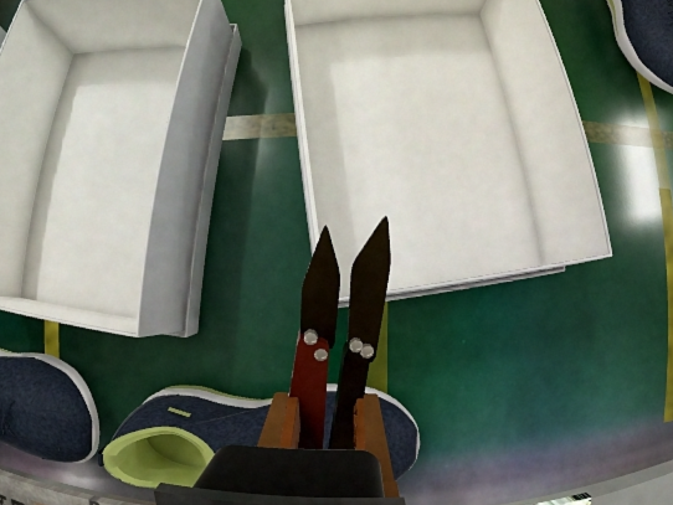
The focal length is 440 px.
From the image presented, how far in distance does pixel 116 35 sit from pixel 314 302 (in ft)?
1.465

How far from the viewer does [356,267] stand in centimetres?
12.3

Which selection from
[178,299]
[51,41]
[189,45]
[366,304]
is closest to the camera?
[366,304]

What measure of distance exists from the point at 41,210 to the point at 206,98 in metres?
0.235

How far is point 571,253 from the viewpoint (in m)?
0.341

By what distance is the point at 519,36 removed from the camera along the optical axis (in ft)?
1.178

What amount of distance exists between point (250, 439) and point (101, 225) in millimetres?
268

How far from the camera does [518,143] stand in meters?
0.415

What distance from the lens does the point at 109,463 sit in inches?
10.70

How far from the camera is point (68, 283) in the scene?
1.314 ft

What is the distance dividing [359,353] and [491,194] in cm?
32.9

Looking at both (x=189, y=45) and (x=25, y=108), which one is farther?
(x=25, y=108)

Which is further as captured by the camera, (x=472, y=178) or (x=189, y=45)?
(x=472, y=178)

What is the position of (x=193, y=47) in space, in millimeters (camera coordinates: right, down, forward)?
(-117, -165, 314)

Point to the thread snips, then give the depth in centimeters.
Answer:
(311,376), 12.6 centimeters

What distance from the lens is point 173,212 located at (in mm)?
327

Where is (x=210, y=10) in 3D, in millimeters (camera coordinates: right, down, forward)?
(-113, -212, 333)

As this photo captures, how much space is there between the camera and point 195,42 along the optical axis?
12.46 inches
